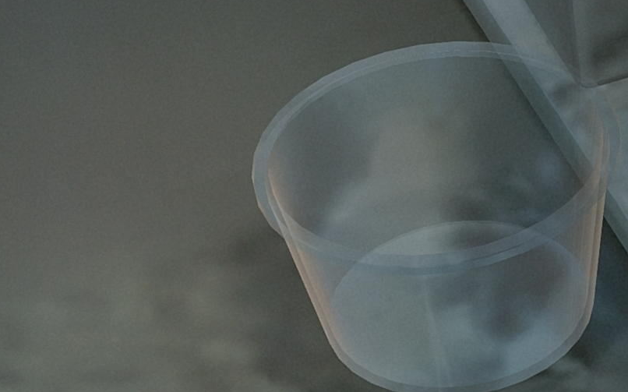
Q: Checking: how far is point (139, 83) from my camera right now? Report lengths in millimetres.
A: 1238
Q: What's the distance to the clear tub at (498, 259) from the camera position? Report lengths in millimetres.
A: 997
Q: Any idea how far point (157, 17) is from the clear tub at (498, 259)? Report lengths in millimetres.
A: 324
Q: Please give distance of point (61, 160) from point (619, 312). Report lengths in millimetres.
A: 256
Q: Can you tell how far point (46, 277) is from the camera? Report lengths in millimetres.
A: 1143
